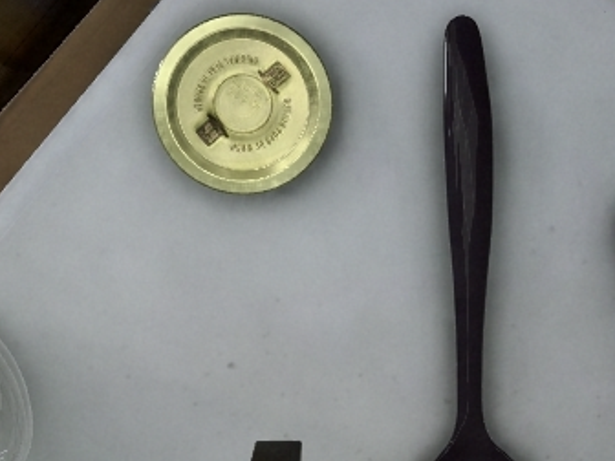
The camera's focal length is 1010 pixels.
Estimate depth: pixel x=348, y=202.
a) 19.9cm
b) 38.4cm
b

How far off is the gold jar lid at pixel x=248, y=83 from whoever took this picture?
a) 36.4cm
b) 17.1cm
a

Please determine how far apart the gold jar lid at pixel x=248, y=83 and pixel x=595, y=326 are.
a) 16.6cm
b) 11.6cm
a

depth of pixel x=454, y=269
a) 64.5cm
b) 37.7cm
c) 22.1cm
b

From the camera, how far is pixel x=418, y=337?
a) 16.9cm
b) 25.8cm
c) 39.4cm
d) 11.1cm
c

